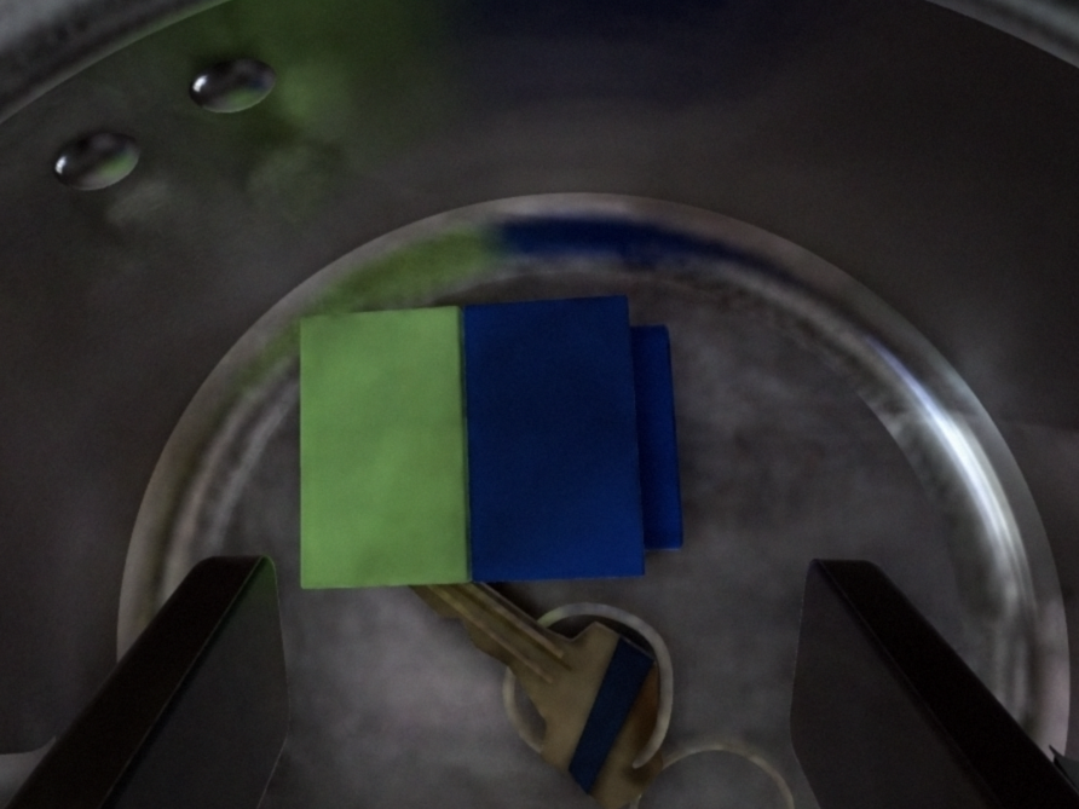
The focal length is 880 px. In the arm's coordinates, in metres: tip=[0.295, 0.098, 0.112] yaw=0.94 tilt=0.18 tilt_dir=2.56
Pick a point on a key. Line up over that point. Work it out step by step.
Key: pixel (592, 716)
Where the gripper would land: (538, 575)
Offset right in the picture ≈ 0.009 m
Offset up in the picture ≈ -0.027 m
Picture right, in the arm's axes = (cos(yaw), sin(yaw)) = (cos(0.94), sin(0.94)) = (0.590, 0.808)
Picture up, in the arm's axes = (-sin(yaw), cos(yaw)) = (-0.808, 0.590)
Move = offset right × picture right + offset up × picture up = 0.009 × (0.590, 0.808) + (-0.027) × (-0.808, 0.590) = (0.027, -0.009) m
New position = tip + move = (0.295, 0.098) + (0.027, -0.009) = (0.322, 0.089) m
Length of the move = √(0.027² + (-0.009)²) = 0.028 m
Already lined up (within 0.02 m)? 0.028 ≥ 0.02, so no
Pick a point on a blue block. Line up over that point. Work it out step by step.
Blue block: pixel (578, 490)
Where the gripper would land: (538, 575)
Offset right in the picture ≈ 0.005 m
Offset up in the picture ≈ 0.012 m
Picture right, in the arm's axes = (cos(yaw), sin(yaw)) = (cos(0.94), sin(0.94)) = (0.590, 0.808)
Picture up, in the arm's axes = (-sin(yaw), cos(yaw)) = (-0.808, 0.590)
Move = offset right × picture right + offset up × picture up = 0.005 × (0.590, 0.808) + 0.012 × (-0.808, 0.590) = (-0.007, 0.011) m
New position = tip + move = (0.295, 0.098) + (-0.007, 0.011) = (0.288, 0.109) m
Length of the move = √((-0.007)² + 0.011²) = 0.013 m
Already lined up (within 0.02 m)? 0.013 < 0.02, so yes
